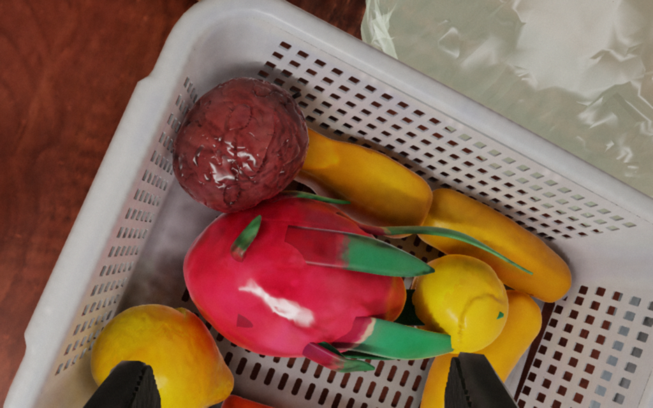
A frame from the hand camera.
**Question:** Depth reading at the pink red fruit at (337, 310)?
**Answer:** 0.378 metres

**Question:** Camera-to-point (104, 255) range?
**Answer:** 0.341 metres

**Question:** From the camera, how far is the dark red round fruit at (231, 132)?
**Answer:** 0.365 metres

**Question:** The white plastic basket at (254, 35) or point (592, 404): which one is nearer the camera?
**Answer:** the white plastic basket at (254, 35)

